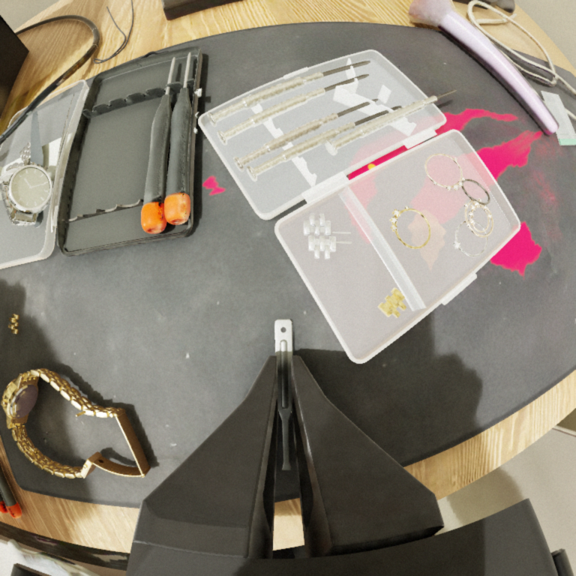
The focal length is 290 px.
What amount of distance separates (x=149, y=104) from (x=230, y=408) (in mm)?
161

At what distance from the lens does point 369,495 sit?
38 millimetres

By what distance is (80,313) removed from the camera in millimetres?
113

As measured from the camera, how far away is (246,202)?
121mm

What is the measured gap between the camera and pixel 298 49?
136 millimetres

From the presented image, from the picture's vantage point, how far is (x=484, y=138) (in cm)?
13.1

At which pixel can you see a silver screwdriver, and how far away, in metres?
(262, 168), 0.111 metres

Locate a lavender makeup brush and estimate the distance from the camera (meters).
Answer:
(506, 73), 0.127 meters

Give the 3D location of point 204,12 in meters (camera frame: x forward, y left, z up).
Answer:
(0.146, 0.065, 0.213)

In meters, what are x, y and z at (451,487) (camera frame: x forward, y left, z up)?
(0.109, -0.085, -0.103)

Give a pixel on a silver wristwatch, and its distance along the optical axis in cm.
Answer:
[23, 193], 10.0 cm

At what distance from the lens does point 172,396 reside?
110 mm

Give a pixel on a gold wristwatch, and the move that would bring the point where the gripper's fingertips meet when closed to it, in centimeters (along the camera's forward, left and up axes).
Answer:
(21, 400), offset (-1.9, 12.7, -2.4)

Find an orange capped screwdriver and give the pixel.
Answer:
[151, 224]

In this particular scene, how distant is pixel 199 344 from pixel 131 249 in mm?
54

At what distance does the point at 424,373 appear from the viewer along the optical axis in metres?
0.114

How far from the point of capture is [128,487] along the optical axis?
10.3cm

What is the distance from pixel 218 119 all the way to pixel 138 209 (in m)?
0.055

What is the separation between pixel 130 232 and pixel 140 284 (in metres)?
0.025

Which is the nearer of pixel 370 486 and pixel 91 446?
pixel 370 486

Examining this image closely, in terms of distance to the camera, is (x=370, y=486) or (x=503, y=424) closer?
(x=370, y=486)
